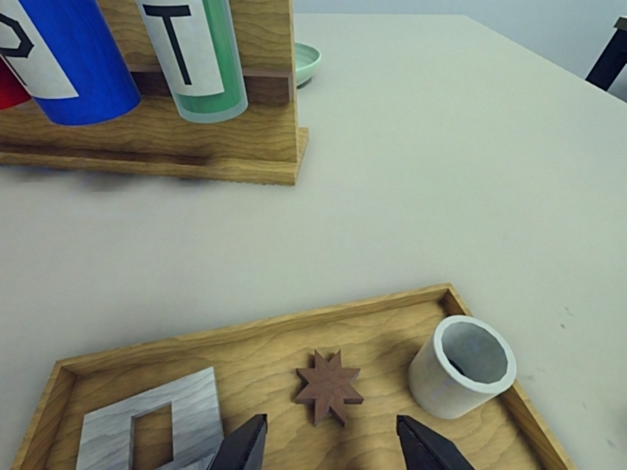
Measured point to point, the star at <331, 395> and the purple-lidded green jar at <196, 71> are 0.148 m apart.
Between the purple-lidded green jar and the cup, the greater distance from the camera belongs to the purple-lidded green jar.
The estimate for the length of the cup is 0.039 m.
